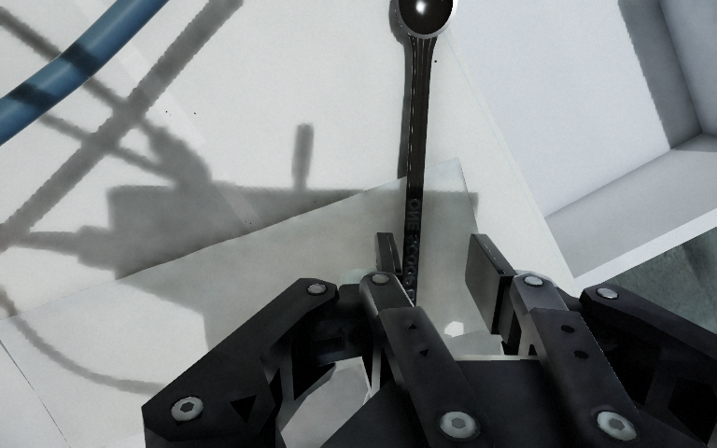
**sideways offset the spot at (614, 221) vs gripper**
Close to 15.5cm right.

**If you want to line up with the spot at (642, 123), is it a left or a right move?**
Right, that's it.

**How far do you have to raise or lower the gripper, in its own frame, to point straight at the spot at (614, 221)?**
Go 3.4cm down.

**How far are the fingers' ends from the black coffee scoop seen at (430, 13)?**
Estimated at 9.0cm.

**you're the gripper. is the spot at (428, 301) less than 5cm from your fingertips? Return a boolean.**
True

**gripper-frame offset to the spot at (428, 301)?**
It's 0.4cm right, 3.0cm down and 1.5cm forward.

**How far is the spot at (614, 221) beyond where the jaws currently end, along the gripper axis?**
About 13.0cm along the axis.

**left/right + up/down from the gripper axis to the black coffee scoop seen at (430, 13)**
You'd move 0.2cm left and 8.8cm up.

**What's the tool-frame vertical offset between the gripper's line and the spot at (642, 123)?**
Target offset 2.8cm up.

